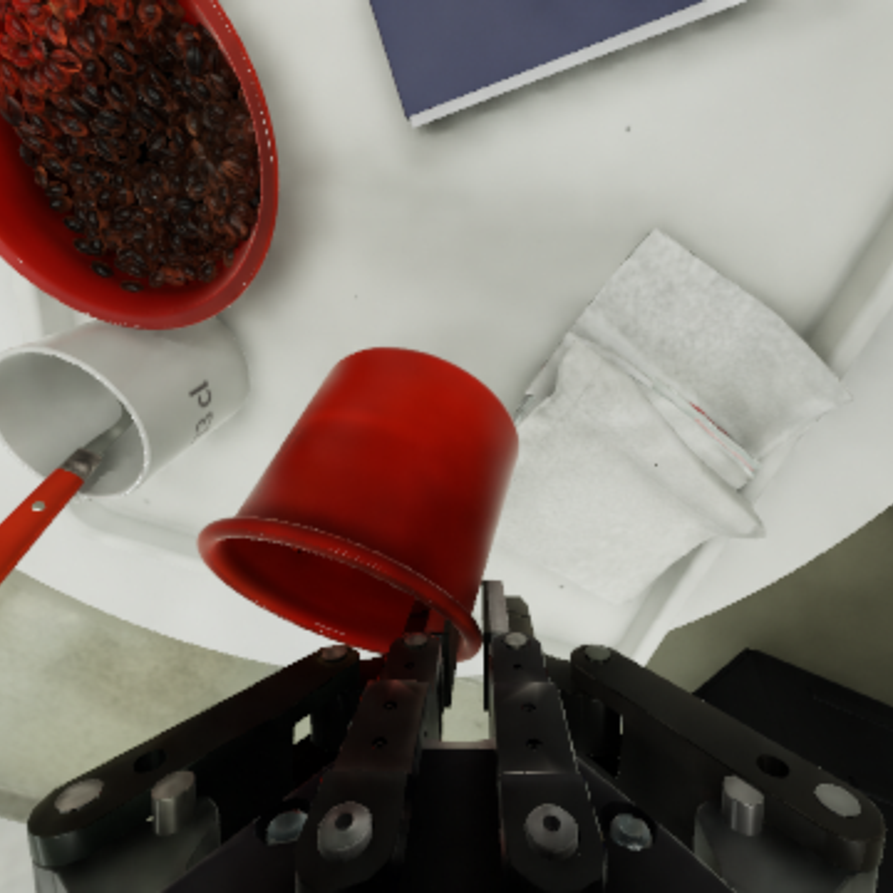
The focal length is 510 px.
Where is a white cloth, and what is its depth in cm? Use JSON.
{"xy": [599, 479], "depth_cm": 31.2}
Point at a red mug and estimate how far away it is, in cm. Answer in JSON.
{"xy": [420, 445], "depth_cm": 15.0}
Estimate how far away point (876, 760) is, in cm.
120.3
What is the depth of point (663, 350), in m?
0.29
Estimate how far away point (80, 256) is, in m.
0.26
